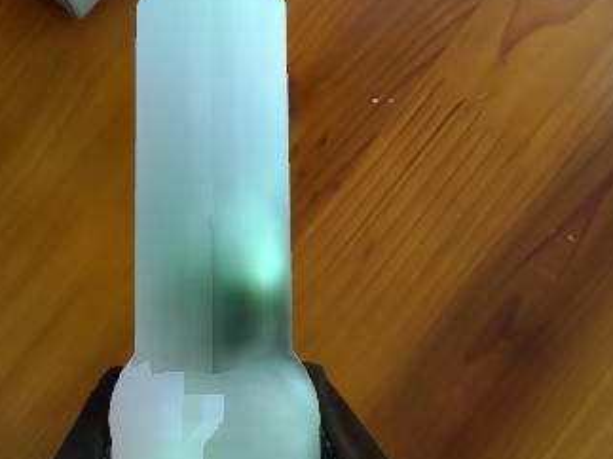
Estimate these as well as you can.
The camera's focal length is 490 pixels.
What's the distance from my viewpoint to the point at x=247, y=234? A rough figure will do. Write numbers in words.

Eight centimetres.

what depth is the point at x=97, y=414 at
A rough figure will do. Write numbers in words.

Eight centimetres.

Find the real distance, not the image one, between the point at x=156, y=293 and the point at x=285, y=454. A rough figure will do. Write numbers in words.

Three centimetres.

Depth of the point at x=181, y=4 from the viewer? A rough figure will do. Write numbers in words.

Eight centimetres.

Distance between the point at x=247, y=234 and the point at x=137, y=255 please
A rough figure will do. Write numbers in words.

Two centimetres.

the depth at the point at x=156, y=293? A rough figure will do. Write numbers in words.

Eight centimetres.

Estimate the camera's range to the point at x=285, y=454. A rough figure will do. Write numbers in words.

Seven centimetres.

